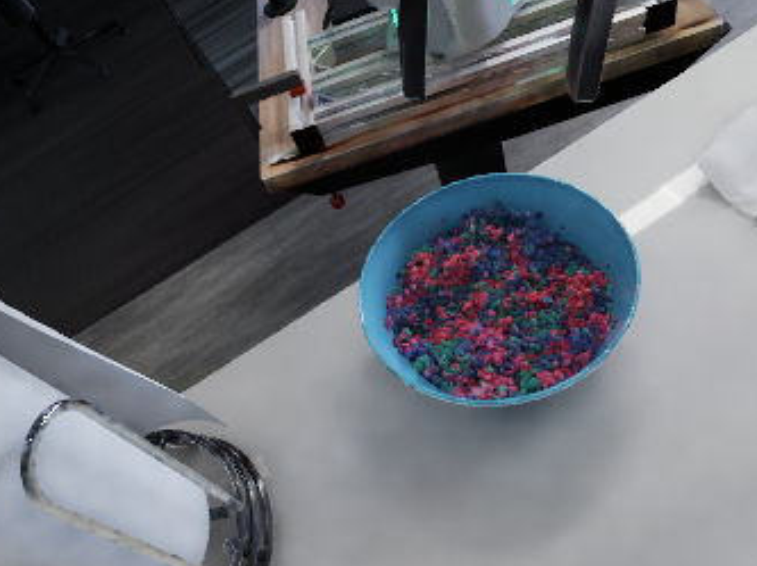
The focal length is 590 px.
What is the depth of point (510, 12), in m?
0.753
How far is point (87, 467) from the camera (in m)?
0.276
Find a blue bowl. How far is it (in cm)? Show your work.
Location: (624, 264)
Endpoints: (359, 289), (640, 289)
Size in pixels = 640 − 359 = 281 px
Actual size ≈ 17.6 cm
Depth = focal length × actual size / size in pixels = 590 × 17.6 / 281 = 37.0 cm
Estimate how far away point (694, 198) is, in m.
0.439
